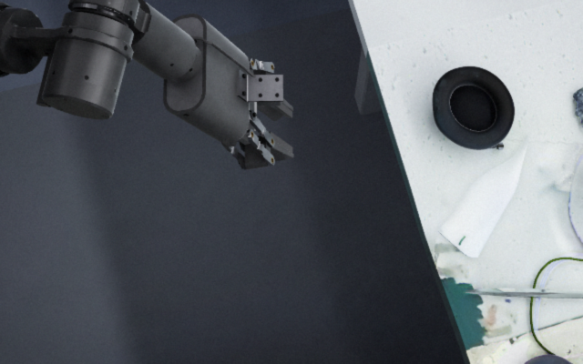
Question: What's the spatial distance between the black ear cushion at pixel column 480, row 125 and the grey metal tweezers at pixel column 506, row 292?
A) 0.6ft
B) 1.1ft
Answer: A) 0.6ft

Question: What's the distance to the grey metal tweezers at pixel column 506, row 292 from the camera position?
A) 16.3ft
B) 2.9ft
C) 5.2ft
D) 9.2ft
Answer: C) 5.2ft

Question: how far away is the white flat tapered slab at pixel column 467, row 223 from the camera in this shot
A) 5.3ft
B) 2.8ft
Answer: A) 5.3ft

